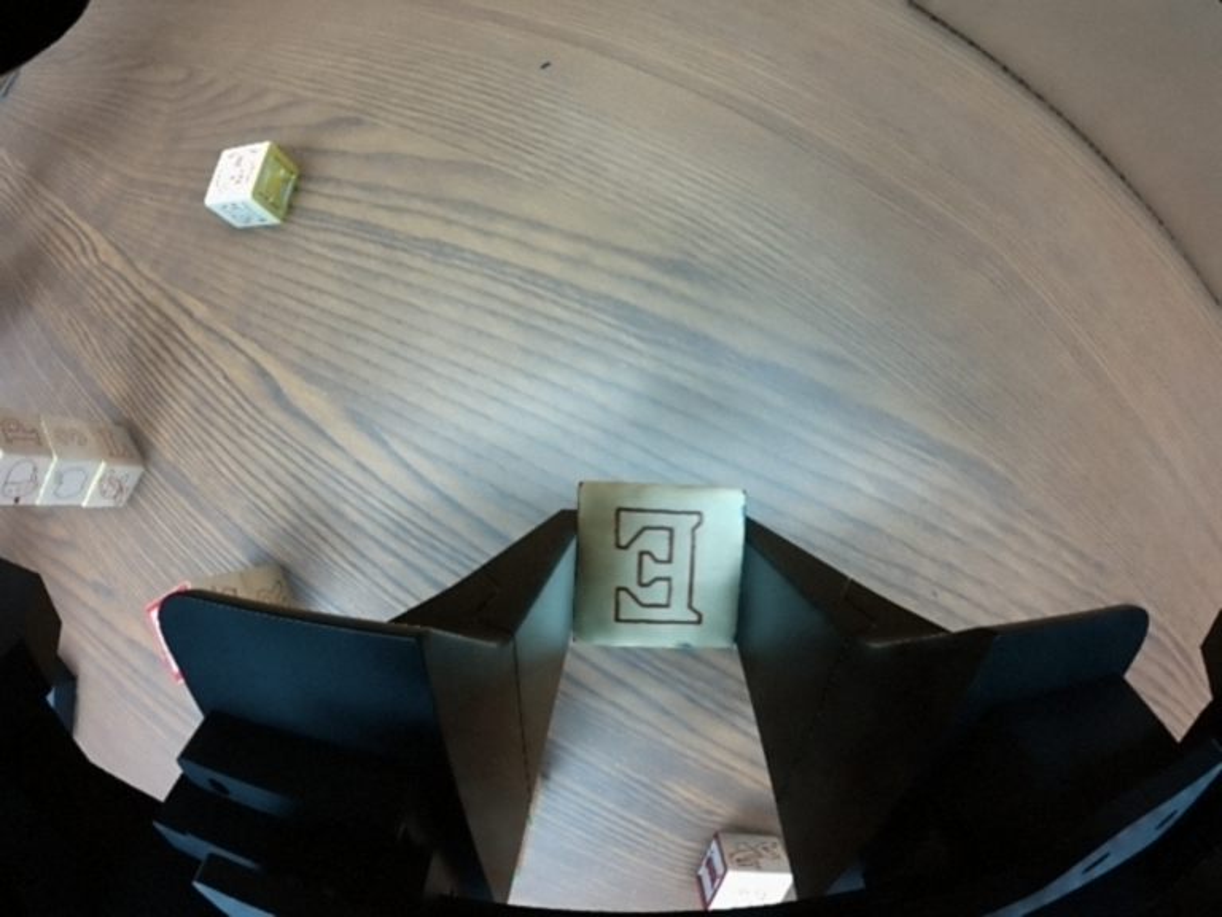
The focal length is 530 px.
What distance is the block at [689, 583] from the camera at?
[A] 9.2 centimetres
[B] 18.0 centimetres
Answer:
[A]
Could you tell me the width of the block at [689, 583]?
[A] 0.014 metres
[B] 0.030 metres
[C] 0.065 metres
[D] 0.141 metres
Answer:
[B]
